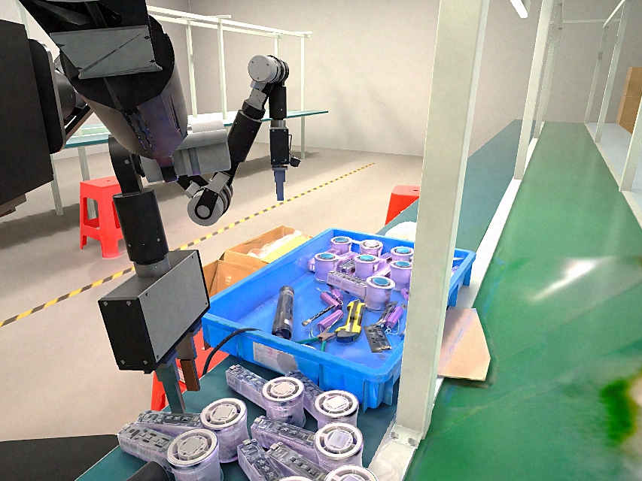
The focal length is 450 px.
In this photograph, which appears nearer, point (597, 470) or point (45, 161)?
point (597, 470)

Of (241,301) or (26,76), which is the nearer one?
(26,76)

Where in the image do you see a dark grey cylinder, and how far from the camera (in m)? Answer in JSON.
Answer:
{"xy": [284, 318], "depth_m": 0.797}

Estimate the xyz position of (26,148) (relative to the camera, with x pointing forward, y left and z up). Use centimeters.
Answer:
(70.0, 46.6, 14.6)

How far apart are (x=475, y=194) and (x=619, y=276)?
81.4 centimetres

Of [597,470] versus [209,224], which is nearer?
[597,470]

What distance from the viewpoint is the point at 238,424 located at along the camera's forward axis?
53.9 cm

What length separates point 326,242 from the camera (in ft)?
3.839

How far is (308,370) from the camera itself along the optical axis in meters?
0.683

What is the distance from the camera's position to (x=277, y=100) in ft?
3.470

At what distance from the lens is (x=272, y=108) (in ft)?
3.501

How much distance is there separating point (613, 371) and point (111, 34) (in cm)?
86.6

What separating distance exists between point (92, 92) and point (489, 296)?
941mm

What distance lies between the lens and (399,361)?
638 mm

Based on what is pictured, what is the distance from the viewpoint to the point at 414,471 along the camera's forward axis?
0.557 meters

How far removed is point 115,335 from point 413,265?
0.339 m

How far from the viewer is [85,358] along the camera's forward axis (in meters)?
1.947

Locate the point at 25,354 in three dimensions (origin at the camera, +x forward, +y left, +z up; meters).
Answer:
(1.964, 1.315, -0.507)
